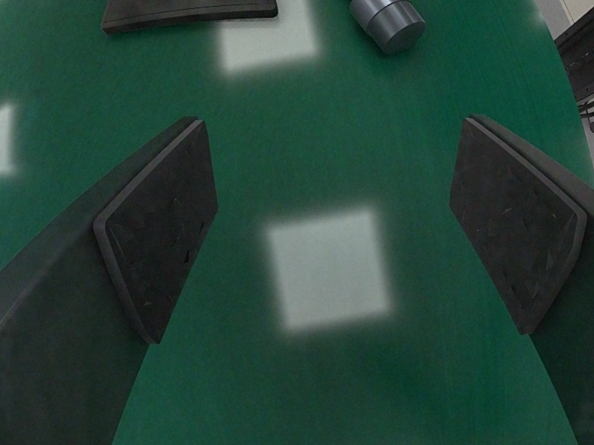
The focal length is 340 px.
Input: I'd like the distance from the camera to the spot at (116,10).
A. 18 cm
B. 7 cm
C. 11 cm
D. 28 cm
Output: A
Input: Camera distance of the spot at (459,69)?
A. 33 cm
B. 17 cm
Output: B
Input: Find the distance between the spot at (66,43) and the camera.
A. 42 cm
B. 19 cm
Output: B
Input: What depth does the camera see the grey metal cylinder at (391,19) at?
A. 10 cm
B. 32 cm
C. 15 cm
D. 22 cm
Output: C
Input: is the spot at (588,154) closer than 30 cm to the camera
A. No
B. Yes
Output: B
